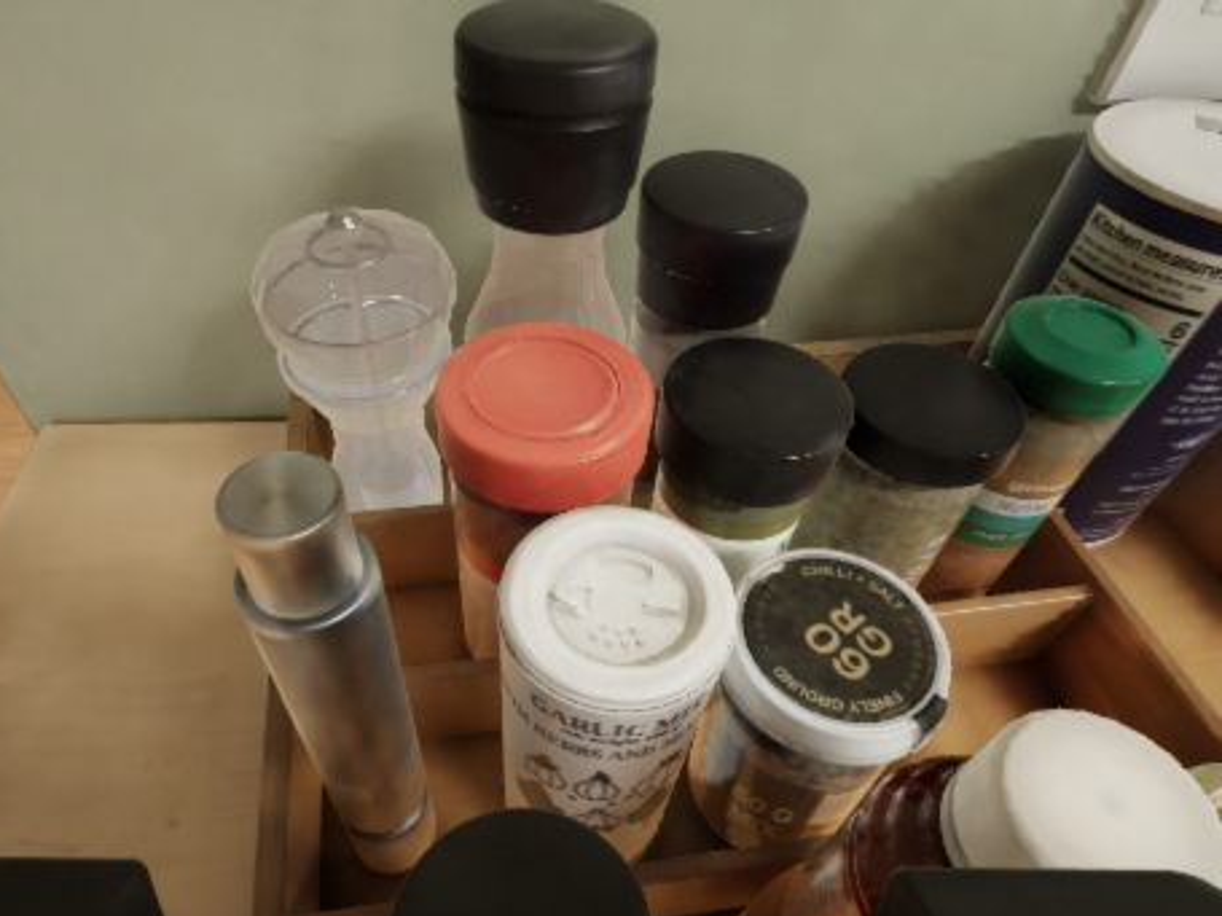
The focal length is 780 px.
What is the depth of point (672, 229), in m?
0.219
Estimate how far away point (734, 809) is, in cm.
21.9
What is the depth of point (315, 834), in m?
0.230
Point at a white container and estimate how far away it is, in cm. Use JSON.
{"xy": [589, 697], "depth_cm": 14.9}
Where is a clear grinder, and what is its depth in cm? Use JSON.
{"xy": [380, 296], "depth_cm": 22.2}
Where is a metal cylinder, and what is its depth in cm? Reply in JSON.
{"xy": [315, 621], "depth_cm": 13.0}
